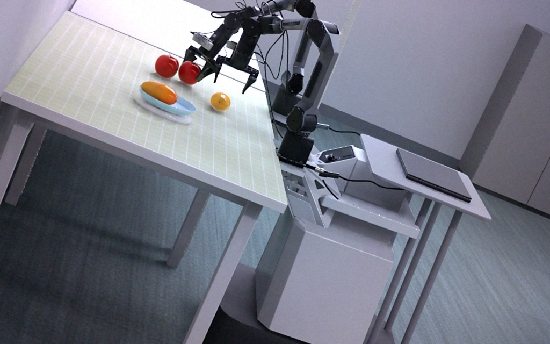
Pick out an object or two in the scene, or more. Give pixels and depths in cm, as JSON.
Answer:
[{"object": "red apple", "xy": [185, 69], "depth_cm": 422.1}, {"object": "blue plate", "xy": [185, 110], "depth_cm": 368.8}, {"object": "white plate", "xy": [145, 103], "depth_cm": 369.4}]

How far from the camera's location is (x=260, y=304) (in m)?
4.164

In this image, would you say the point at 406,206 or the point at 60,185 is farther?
the point at 60,185

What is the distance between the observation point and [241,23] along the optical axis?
167.84 inches

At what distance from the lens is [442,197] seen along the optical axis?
401.4cm

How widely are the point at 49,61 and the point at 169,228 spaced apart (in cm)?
160.8

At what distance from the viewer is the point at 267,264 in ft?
14.167

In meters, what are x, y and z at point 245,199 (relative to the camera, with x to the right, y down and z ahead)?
(-0.081, 0.075, 3.401)

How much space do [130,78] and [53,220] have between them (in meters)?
0.971

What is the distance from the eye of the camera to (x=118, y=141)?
3277 millimetres

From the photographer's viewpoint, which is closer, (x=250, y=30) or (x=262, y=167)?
(x=262, y=167)

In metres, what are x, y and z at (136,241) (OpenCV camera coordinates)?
(-0.546, 0.271, 4.919)

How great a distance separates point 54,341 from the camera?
3771mm

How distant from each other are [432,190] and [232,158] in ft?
2.617

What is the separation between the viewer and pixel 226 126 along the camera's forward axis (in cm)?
393.4

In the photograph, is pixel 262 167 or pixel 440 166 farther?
pixel 440 166

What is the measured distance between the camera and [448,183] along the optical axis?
13.596 ft

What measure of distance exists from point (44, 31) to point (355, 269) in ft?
4.101
